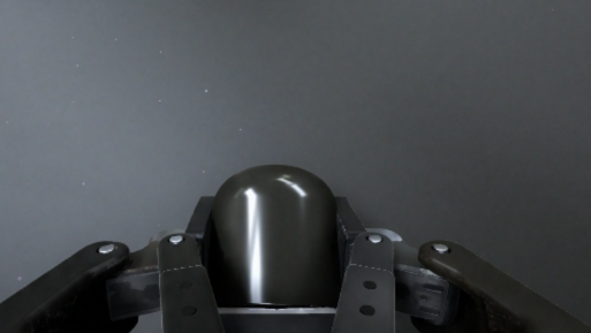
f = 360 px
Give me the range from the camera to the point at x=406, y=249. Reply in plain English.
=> Roughly 4.7 inches from the viewpoint.
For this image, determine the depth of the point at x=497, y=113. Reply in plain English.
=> Depth: 9.5 inches.
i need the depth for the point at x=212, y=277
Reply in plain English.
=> Maybe 4.9 inches.
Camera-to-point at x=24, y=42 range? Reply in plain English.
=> That's 9.4 inches.
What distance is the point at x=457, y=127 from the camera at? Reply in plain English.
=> 9.3 inches.
